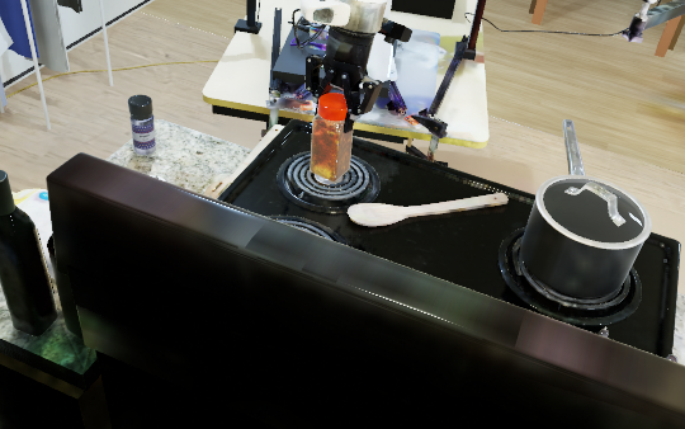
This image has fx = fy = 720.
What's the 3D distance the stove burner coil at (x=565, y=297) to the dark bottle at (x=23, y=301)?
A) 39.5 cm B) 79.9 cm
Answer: B) 79.9 cm
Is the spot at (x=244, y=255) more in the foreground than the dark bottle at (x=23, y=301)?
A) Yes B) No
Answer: A) Yes
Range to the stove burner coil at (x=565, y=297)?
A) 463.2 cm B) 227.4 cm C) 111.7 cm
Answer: C) 111.7 cm
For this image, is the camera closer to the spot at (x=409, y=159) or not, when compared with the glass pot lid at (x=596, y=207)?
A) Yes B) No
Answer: B) No
